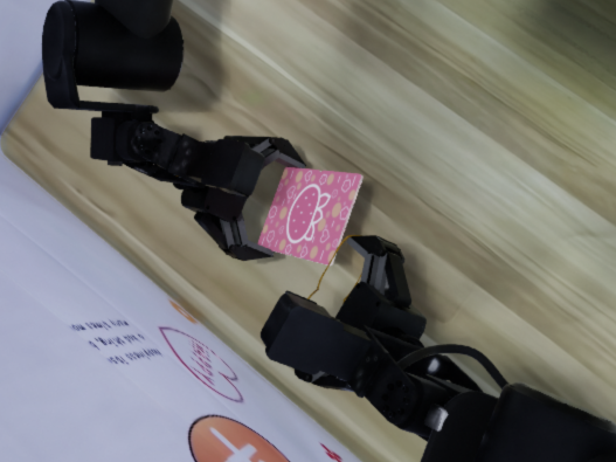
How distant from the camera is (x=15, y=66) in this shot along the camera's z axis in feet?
3.21

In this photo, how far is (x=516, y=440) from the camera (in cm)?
48.7

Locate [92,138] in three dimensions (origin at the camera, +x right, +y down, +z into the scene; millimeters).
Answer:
(-218, -94, 781)

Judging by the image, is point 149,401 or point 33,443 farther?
point 149,401

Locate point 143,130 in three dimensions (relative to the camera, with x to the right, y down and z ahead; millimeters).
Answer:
(-153, -94, 719)

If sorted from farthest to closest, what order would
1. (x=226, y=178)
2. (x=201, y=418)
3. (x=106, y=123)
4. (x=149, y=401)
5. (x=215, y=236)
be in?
(x=215, y=236)
(x=106, y=123)
(x=226, y=178)
(x=201, y=418)
(x=149, y=401)

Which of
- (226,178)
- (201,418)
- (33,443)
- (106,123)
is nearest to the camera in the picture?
(33,443)

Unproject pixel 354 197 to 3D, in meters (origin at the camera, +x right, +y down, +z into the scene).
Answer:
(0.047, -0.034, 0.792)

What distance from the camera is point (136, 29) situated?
0.72 m

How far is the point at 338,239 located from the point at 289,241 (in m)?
0.08

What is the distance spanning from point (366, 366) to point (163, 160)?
289mm

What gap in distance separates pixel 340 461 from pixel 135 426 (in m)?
0.34

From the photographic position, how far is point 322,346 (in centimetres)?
57.8

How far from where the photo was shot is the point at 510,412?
497mm

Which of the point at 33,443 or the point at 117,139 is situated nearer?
the point at 33,443

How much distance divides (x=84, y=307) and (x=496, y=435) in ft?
1.21

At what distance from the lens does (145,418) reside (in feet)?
1.88

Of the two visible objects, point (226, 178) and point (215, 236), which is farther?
point (215, 236)

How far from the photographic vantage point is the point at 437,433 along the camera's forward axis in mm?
538

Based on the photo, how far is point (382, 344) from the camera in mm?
615

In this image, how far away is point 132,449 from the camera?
0.53 metres

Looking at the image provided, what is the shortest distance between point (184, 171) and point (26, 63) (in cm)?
38.1

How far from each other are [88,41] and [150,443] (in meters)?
0.36
